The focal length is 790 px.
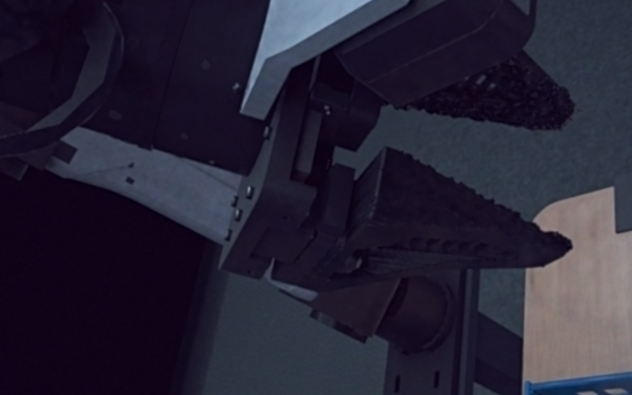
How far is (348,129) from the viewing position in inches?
8.33

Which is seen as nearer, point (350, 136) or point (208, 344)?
point (350, 136)

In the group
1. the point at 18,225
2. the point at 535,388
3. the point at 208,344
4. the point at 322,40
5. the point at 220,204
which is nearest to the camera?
the point at 322,40

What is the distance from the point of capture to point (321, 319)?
1.828ft

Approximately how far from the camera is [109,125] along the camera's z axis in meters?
0.22

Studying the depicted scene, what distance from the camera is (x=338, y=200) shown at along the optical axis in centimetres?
21.0

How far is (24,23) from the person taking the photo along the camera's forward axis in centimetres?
17.2

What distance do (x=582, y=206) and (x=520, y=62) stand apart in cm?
38.3

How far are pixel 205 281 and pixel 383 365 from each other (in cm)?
71.2

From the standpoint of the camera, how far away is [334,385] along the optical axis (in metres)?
1.54

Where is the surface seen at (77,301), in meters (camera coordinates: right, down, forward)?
(-0.487, 0.212, 1.630)

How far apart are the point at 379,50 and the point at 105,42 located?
69 mm

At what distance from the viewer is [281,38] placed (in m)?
0.17

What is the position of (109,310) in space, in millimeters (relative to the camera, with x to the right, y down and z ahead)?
(-433, 239, 1676)

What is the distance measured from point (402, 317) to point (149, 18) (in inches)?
16.92

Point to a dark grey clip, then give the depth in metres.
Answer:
[624,183], 0.580 metres

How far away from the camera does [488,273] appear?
139.2 cm

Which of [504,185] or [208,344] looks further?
[208,344]
